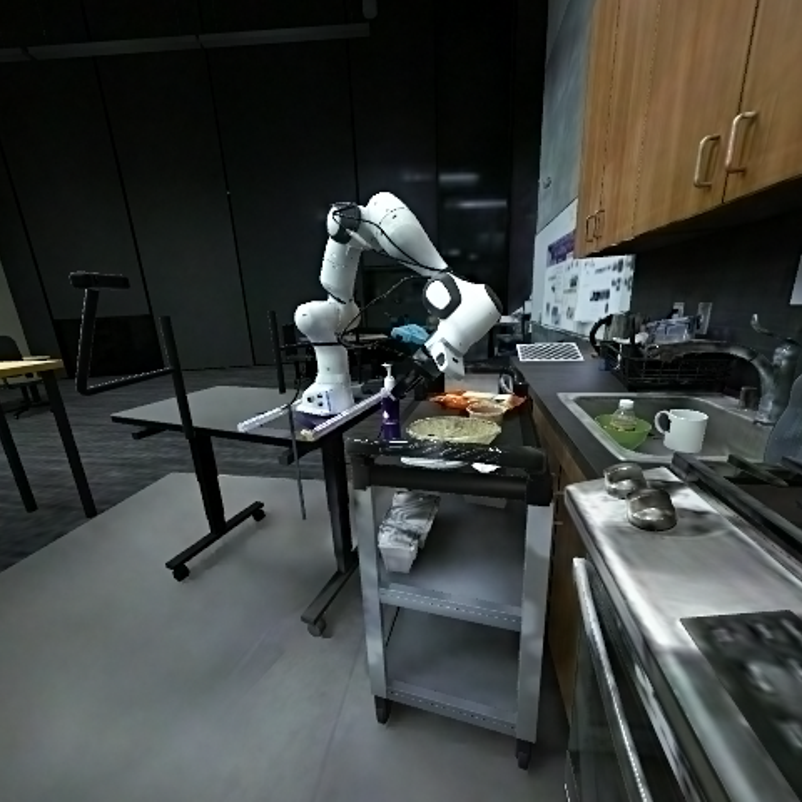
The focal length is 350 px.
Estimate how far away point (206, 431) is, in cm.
123.4
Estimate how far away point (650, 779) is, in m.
0.377
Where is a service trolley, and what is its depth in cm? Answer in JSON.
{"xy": [473, 634], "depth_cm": 112.4}
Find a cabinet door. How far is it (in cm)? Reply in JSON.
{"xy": [597, 47], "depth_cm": 152.8}
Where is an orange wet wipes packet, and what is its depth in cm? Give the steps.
Position in the image: (503, 400)
Edge pixels: (436, 397), (517, 405)
Size in the image = √((517 - 436)² + (405 - 397)²) = 81 px
Actual size ≈ 27.1 cm
Depth = focal length · actual size / size in the image = 350 · 27.1 / 81 = 117.1 cm
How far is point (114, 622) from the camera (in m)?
1.431
